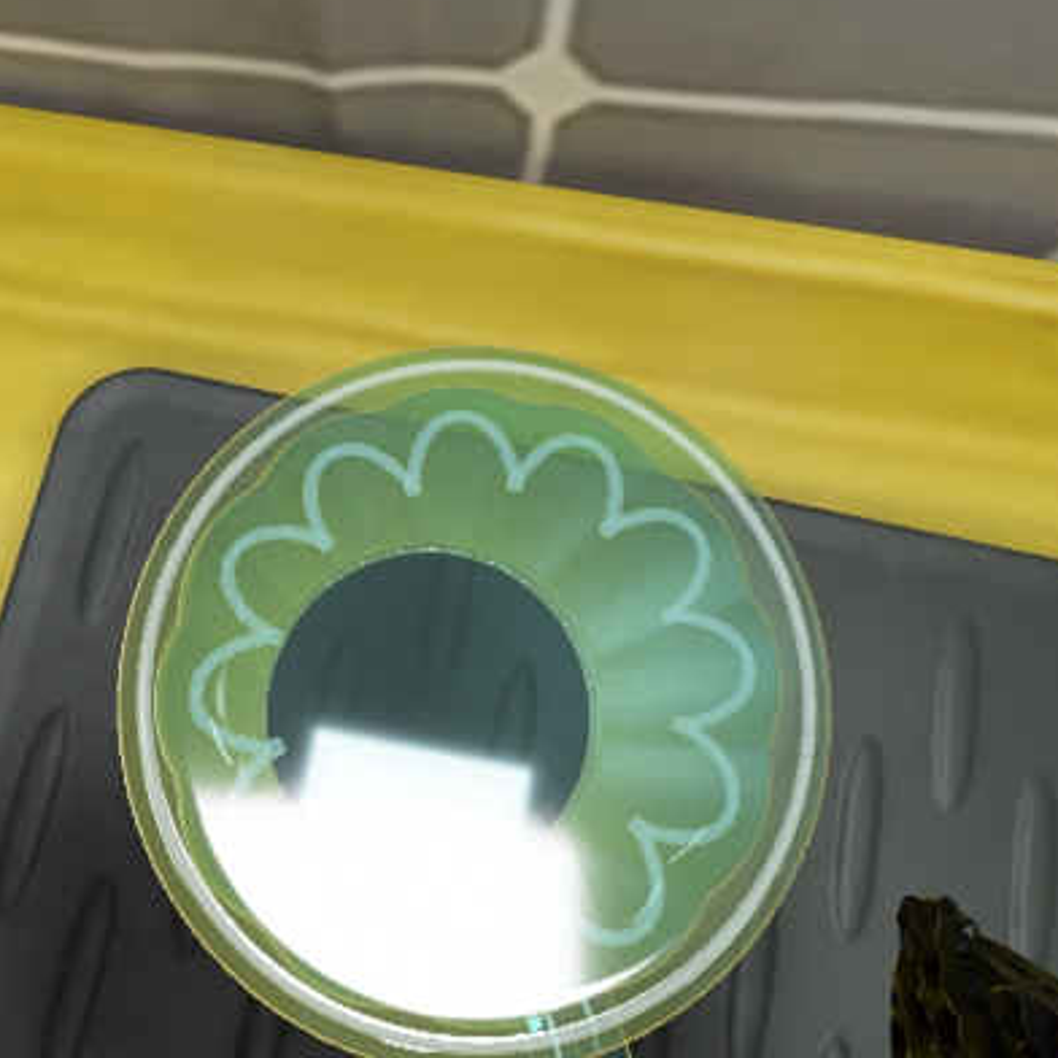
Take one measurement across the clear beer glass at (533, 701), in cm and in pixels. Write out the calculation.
True span ~ 7.0 cm
Endpoints: (119, 701), (831, 701)
Span in the image = 831 - 119 = 712 px
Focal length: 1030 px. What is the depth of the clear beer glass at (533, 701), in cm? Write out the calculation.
Distance = focal length * true span / span in the image = 1030 * 7.0 / 712 = 10.1 cm
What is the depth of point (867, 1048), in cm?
22.0
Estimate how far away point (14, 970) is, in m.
0.22
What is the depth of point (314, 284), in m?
0.26
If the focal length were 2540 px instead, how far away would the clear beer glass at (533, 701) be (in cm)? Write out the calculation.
Distance = focal length * true span / span in the image = 2540 * 7.0 / 712 = 25.0 cm
